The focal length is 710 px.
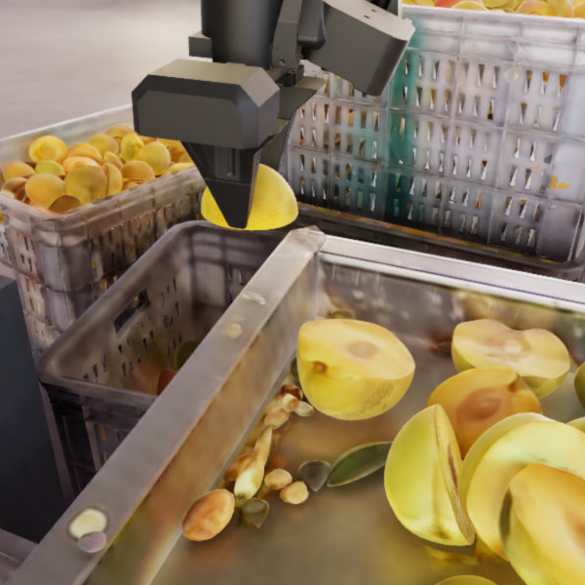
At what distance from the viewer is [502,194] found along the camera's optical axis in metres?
0.849

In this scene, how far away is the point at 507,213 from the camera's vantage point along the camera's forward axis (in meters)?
0.858

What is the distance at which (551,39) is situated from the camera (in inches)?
29.18

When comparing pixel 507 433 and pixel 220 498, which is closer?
pixel 507 433

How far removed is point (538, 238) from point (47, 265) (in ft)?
2.135

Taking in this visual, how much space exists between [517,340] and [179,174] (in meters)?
0.739

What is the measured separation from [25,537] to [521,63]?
67.9 centimetres

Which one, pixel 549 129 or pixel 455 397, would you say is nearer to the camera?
pixel 455 397

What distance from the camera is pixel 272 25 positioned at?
0.360 m

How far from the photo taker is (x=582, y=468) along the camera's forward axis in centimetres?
31.5

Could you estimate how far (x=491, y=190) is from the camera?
855 millimetres

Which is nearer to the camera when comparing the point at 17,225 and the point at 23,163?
the point at 17,225

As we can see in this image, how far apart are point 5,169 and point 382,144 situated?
671mm

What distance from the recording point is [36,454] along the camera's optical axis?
61.7 cm

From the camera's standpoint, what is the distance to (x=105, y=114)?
134.2 cm

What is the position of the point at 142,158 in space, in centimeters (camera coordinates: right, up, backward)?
(-25.3, 22.7, -120.3)

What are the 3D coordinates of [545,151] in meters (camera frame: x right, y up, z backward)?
(0.284, 0.158, -0.801)
